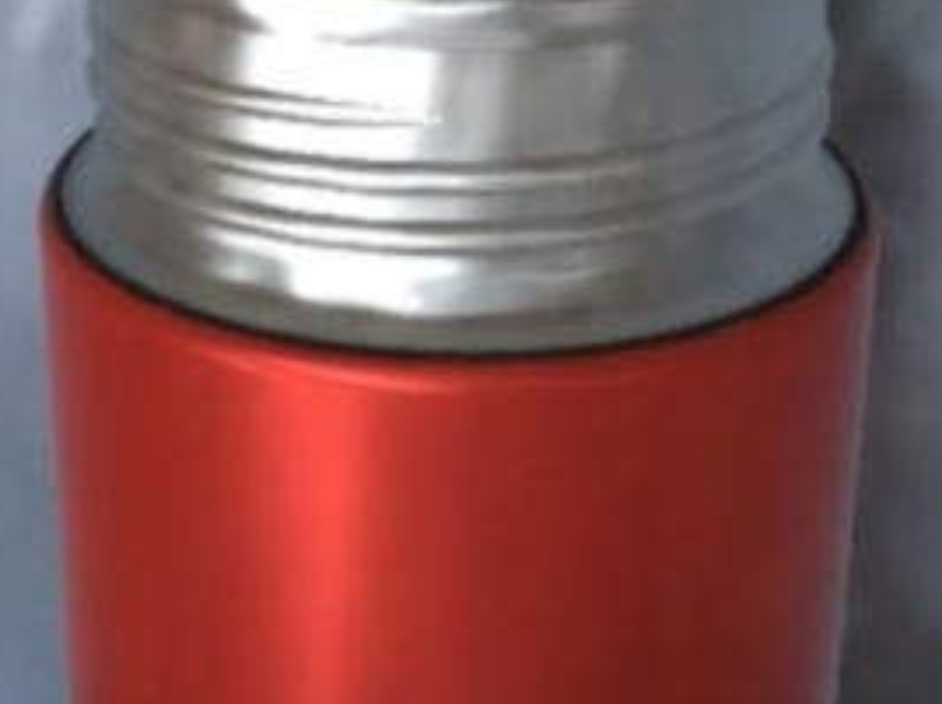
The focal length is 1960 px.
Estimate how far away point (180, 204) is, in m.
0.135
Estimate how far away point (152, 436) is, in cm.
13.7
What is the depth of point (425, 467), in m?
0.128
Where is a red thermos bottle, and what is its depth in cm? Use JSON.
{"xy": [474, 467], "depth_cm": 12.7}
